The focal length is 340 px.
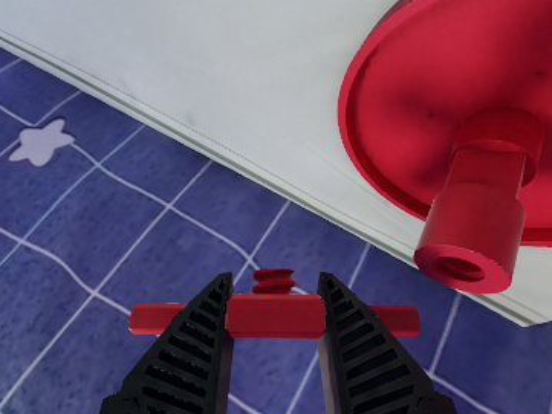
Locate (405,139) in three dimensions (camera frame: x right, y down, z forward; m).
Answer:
(0.093, -0.048, 0.244)

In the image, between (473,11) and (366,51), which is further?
(366,51)

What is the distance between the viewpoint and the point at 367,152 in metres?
0.273

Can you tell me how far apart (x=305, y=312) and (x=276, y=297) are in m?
0.010

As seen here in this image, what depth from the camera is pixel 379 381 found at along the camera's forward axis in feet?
0.301

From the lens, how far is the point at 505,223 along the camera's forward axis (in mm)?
156

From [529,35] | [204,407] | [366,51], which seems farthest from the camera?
[366,51]

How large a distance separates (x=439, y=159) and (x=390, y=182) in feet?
0.163

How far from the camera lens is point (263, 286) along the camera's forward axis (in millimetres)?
159

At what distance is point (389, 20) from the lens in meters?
0.172

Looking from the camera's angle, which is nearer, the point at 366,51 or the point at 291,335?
the point at 291,335

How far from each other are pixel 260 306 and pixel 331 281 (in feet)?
0.090

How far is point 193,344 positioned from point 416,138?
20.6cm

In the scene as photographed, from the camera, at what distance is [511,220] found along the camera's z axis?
15.8cm

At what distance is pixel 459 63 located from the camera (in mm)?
185

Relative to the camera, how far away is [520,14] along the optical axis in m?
0.155

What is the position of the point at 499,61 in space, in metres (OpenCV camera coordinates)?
(0.113, -0.074, 0.175)

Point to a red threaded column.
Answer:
[462, 242]
